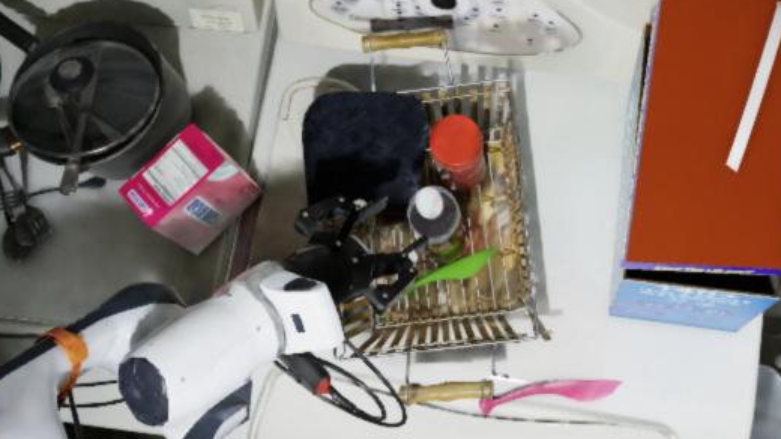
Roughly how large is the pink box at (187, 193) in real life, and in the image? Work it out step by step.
Physical size ≈ 12.6 cm
Endpoints: (151, 228), (228, 155)
Size in the image = sqrt((228 - 151)^2 + (228 - 155)^2) = 106 px
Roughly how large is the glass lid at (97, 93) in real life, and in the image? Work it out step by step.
Physical size ≈ 18.6 cm
Endpoints: (9, 123), (157, 74)
Size in the image = sqrt((157 - 9)^2 + (123 - 74)^2) = 156 px
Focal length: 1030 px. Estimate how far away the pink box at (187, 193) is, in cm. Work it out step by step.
Distance from the camera = focal length * physical size / size in the image = 1030 * 12.6 / 106 = 122.4 cm
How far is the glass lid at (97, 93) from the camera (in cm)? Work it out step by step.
Distance from the camera = focal length * physical size / size in the image = 1030 * 18.6 / 156 = 122.8 cm
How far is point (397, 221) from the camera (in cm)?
130.0
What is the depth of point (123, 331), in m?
1.00
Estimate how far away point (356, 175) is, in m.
1.25
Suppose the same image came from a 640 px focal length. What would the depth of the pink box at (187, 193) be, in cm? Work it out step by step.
Distance from the camera = focal length * physical size / size in the image = 640 * 12.6 / 106 = 76.1 cm
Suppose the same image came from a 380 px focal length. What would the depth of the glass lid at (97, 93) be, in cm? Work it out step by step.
Distance from the camera = focal length * physical size / size in the image = 380 * 18.6 / 156 = 45.3 cm
